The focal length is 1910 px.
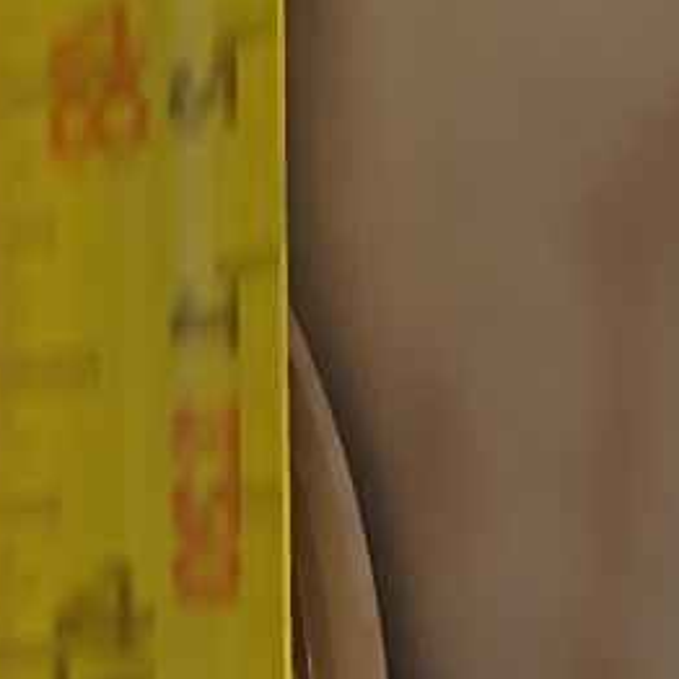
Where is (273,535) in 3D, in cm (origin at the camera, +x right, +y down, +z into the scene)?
(-0.3, 0.8, 7.9)

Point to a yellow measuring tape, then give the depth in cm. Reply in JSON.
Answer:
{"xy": [99, 623], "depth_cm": 8.5}

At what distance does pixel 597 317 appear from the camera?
0.324 ft

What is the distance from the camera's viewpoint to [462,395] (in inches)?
3.95

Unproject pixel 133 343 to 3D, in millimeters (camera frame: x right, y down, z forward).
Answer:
(-9, 0, 85)

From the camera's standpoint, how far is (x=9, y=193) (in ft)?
0.281

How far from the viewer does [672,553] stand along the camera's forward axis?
98 mm

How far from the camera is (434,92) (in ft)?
0.330

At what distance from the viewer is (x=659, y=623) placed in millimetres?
98

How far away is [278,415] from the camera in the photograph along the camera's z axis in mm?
79

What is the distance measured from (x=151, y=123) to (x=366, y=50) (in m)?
0.020

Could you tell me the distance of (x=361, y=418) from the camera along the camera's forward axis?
101 millimetres
